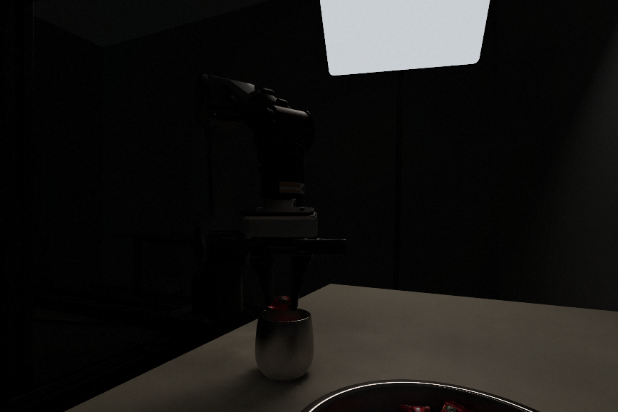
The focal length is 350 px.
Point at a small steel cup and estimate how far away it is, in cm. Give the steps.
Position in the image: (290, 348)
Opposite edges: (255, 344), (313, 344)
Apparent size = 313 − 255 = 58 px
Actual size ≈ 7.2 cm
Distance = focal length × actual size ÷ apparent size = 350 × 7.2 ÷ 58 = 43.4 cm
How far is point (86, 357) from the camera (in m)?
0.533
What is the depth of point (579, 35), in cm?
140.8
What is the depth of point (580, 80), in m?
1.398
